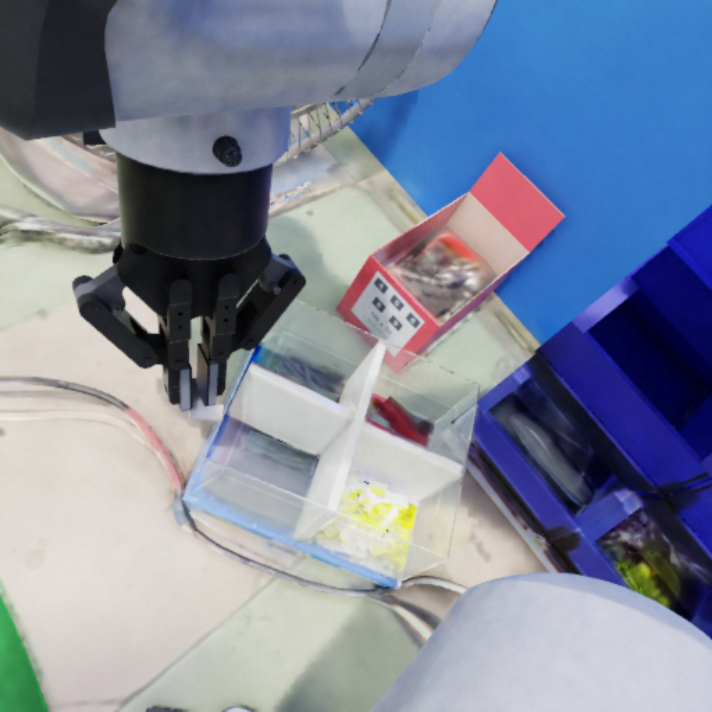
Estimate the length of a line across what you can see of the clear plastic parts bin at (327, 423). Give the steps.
Physical size: about 20.2 cm
Opposite edges: (228, 396), (458, 502)
Apparent size = sqrt((458 - 228)^2 + (502 - 396)^2) = 253 px
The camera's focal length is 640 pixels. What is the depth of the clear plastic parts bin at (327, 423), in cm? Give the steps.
Distance = focal length * physical size / apparent size = 640 * 20.2 / 253 = 51.1 cm
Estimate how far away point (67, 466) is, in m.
0.494
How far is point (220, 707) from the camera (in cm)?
45.4
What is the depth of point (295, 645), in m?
0.491
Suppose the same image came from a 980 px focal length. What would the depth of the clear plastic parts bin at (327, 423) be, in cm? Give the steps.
Distance = focal length * physical size / apparent size = 980 * 20.2 / 253 = 78.2 cm
